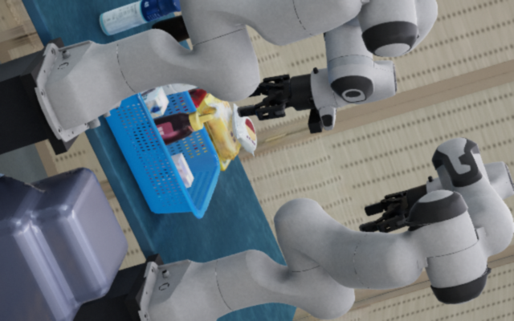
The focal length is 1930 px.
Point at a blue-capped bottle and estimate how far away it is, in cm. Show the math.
Pixel: (145, 9)
Edges: (100, 26), (157, 7)
Apparent size = √((157 − 100)² + (26 − 7)²) = 60 px
Actual size ≈ 13.4 cm
Depth = focal length × actual size ÷ apparent size = 1930 × 13.4 ÷ 60 = 431.0 cm
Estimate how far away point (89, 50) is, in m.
3.74
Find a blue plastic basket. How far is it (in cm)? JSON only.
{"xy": [204, 167], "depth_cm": 423.0}
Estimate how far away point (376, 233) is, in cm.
368.4
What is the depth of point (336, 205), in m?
5.12
